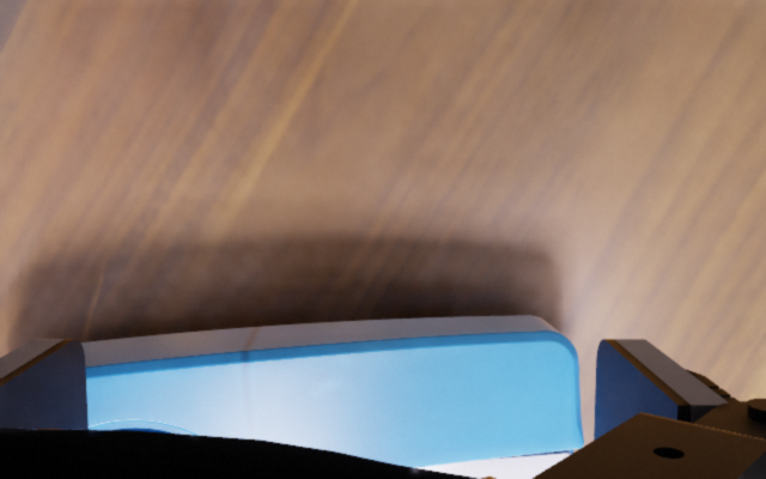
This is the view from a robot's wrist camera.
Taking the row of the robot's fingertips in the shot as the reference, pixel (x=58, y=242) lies above it.
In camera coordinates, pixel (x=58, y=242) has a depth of 9.6 in.
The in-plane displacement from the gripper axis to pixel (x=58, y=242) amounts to 3.5 in to the left and 0.5 in up.
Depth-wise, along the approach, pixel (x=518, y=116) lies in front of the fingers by 4.2 in.
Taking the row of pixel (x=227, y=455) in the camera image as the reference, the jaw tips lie above it.
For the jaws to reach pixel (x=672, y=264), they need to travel 3.7 in to the right, 0.2 in up and 4.1 in forward.
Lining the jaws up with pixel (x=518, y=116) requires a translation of 1.9 in to the right and 2.0 in up.
